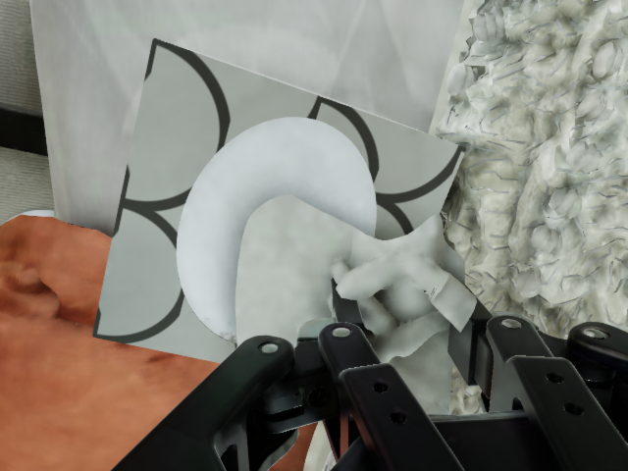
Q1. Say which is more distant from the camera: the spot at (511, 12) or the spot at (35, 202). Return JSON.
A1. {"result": "spot at (35, 202)"}

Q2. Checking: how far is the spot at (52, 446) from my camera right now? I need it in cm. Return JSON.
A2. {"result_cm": 30.3}

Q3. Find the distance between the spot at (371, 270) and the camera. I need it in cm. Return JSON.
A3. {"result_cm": 14.4}

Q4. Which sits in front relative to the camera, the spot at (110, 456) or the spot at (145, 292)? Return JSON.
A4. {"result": "spot at (145, 292)"}

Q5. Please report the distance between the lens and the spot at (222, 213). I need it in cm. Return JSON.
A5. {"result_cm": 17.1}

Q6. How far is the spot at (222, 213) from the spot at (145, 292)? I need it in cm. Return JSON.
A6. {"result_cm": 4.1}

